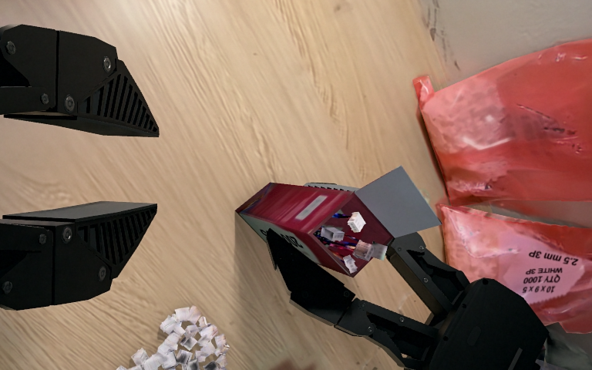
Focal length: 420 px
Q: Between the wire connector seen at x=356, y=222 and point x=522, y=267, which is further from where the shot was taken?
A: Point x=522, y=267, it's more distant.
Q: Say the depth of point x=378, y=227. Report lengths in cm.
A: 27.4 cm, roughly.
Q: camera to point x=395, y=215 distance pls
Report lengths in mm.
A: The depth is 257 mm.
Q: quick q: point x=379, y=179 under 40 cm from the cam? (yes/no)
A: yes
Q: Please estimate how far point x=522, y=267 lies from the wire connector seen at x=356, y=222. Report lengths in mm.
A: Roughly 268 mm.
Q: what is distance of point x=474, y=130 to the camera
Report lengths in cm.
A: Close to 41.6 cm.
